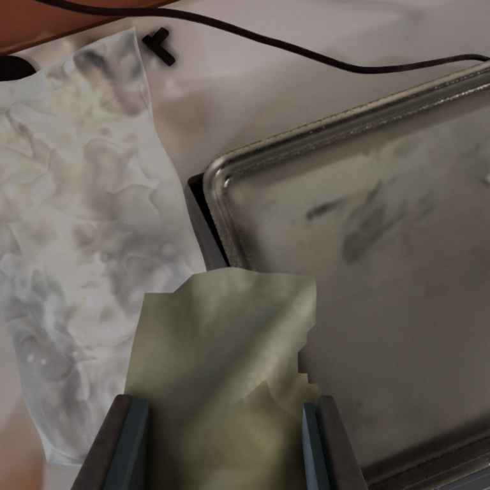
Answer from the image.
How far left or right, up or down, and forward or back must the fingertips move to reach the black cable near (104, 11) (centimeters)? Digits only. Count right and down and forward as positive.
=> [-7.2, -10.3, +20.7]
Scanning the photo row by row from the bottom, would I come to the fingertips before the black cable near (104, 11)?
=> yes
